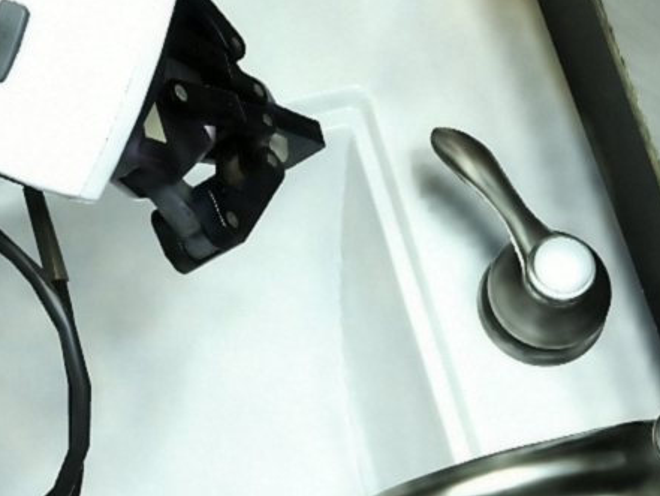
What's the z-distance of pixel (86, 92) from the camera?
397 millimeters
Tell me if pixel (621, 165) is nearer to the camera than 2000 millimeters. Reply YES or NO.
YES
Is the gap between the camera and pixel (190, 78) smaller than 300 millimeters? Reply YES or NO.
NO
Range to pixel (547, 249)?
712 millimeters
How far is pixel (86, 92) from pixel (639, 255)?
432 millimeters
